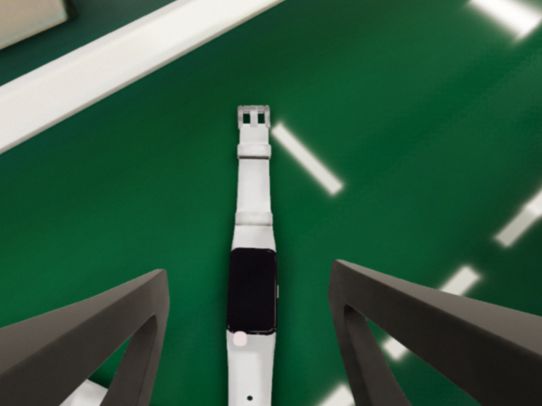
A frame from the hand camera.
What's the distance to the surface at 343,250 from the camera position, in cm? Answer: 17.2 cm.
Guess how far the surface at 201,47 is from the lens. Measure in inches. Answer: 9.0 in, roughly.
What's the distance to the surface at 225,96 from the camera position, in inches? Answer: 8.3 in from the camera.
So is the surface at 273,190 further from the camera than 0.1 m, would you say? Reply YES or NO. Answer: YES
